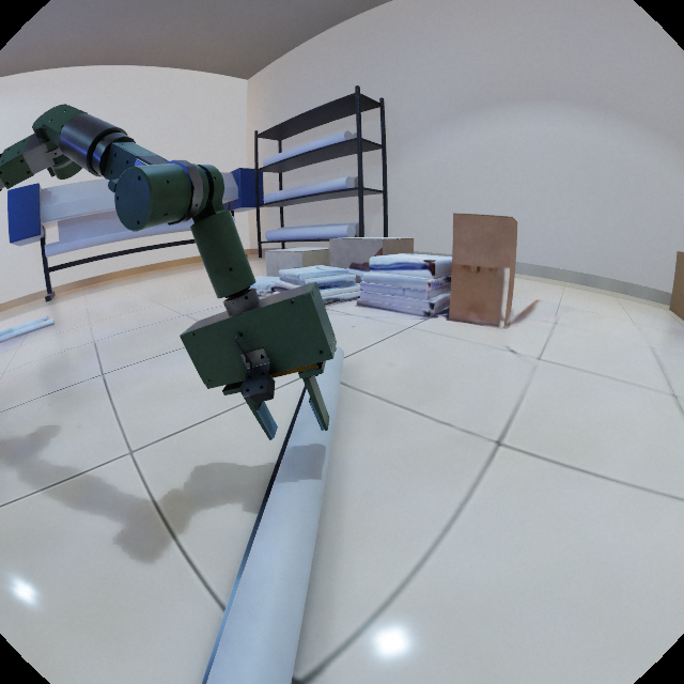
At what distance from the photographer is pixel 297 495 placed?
0.291 metres

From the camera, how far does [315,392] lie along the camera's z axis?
337 millimetres

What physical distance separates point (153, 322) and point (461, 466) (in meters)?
1.217

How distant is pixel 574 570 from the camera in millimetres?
190

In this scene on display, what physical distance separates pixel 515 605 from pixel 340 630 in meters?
0.159

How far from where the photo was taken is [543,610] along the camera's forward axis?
16.1 centimetres

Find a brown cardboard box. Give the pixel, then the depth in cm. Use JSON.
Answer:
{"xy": [482, 261], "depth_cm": 88.4}

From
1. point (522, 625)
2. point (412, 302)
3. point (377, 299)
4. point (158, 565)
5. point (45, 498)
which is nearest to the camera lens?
point (522, 625)

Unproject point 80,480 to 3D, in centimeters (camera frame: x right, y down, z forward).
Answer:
(-38.6, 20.5, 30.9)

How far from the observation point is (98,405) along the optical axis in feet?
1.661

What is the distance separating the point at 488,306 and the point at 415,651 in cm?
93.9

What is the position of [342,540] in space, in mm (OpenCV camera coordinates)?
(1, 206, 277)

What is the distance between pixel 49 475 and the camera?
0.299 meters

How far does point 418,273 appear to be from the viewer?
102.4cm

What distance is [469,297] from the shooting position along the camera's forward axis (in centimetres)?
94.5

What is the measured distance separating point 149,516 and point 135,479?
0.265 ft

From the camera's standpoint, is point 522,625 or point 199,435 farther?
point 199,435

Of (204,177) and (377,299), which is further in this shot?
(377,299)
